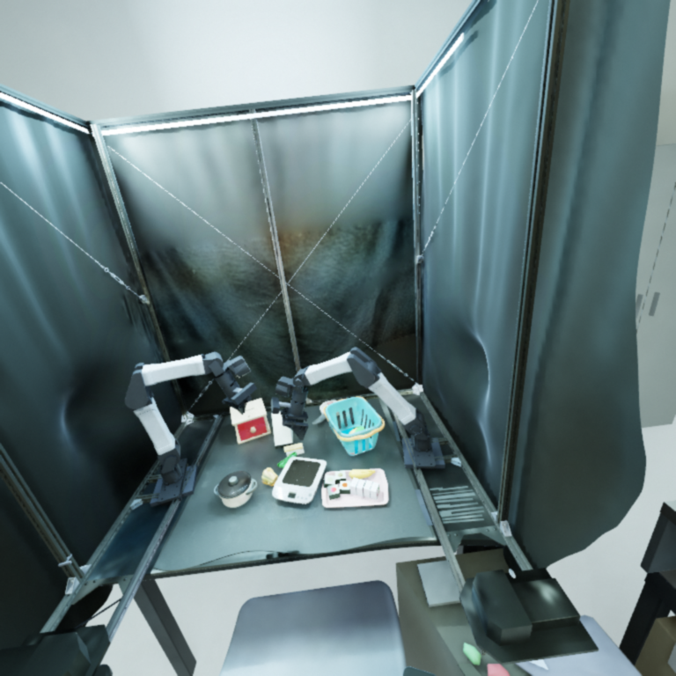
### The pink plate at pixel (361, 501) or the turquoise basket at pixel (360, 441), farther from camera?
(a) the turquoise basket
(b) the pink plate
(a)

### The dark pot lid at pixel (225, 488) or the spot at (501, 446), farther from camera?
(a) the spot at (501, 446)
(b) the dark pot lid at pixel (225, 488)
(b)

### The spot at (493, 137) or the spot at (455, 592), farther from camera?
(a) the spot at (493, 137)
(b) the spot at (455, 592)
(b)

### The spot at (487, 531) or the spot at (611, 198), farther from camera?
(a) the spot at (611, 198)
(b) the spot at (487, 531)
(b)

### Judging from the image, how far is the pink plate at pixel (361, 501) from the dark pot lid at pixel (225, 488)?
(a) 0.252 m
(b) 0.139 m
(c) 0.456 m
(c)

